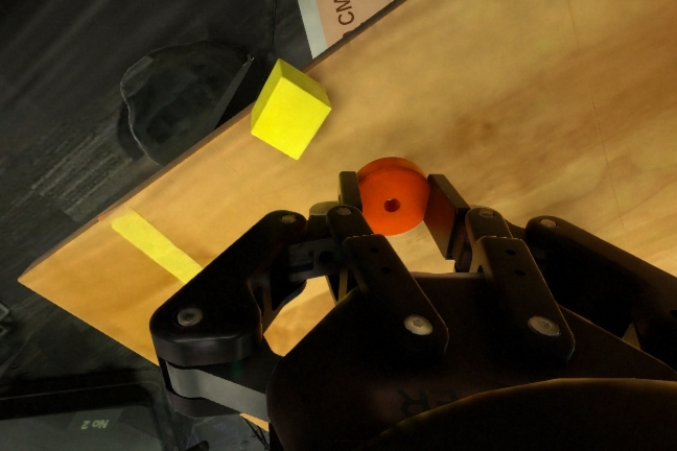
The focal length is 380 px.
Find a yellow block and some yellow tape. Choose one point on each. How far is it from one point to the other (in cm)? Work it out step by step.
Yellow block: pixel (299, 105), depth ≈ 18.7 cm
Yellow tape: pixel (138, 232), depth ≈ 26.7 cm
Offset in the image plane ≈ 13.7 cm
Depth offset = 26.7 − 18.7 = 8.0 cm
Straight-line distance = √(offset in the image plane² + depth offset²) = √(13.7² + 8.0²) = 15.9 cm
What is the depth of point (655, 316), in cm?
8.7
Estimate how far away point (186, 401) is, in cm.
8.4
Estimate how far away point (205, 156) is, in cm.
23.4
